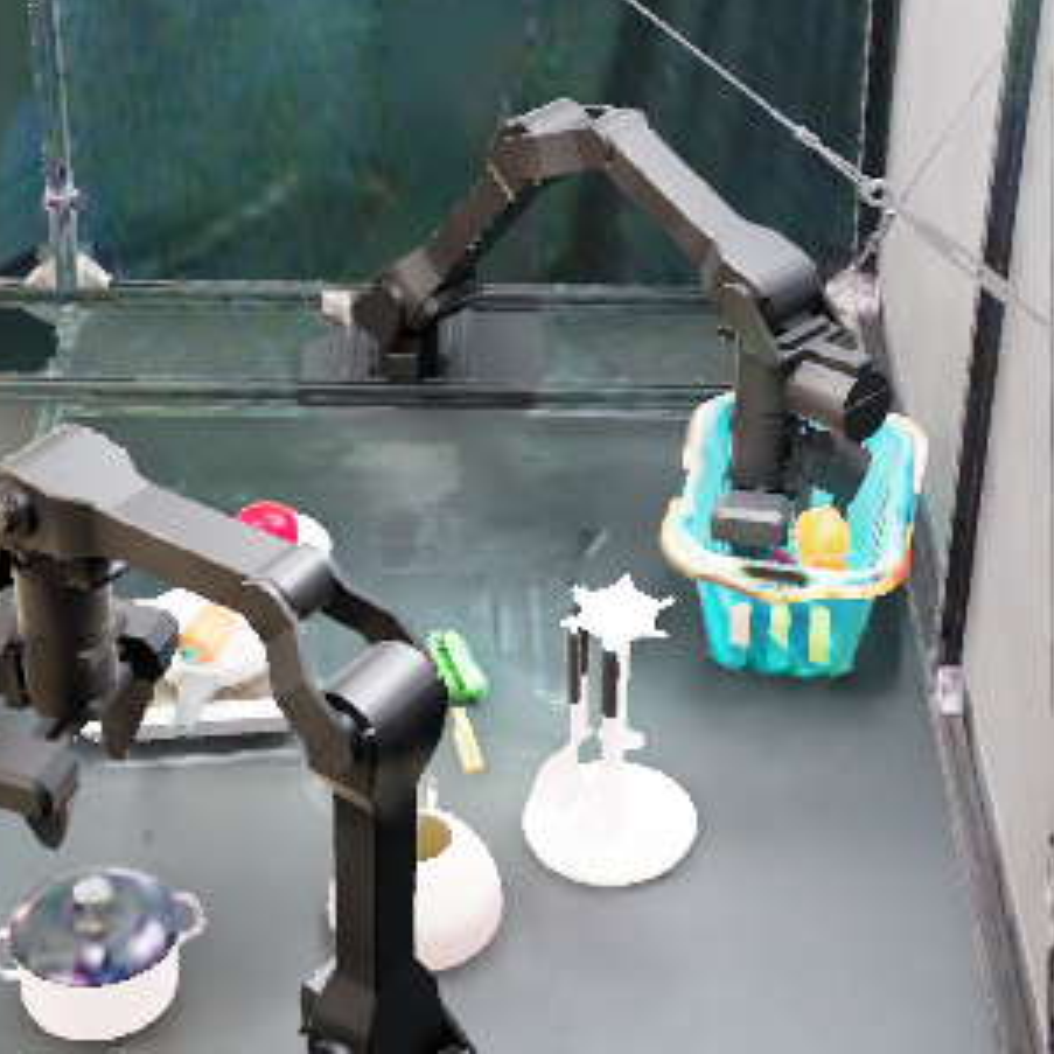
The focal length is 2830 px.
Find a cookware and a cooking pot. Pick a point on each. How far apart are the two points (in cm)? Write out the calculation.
Cookware: at (99, 933), depth ≈ 187.7 cm
Cooking pot: at (124, 1010), depth ≈ 188.4 cm
Difference in the image plane ≈ 5.5 cm
Depth difference = 188.4 - 187.7 = 0.7 cm
Straight-line distance = sqrt(difference in the image plane^2 + depth difference^2) = sqrt(5.5^2 + 0.7^2) = 5.5 cm
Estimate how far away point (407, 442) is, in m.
2.507
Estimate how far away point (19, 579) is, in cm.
172.0
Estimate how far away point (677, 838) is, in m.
2.087
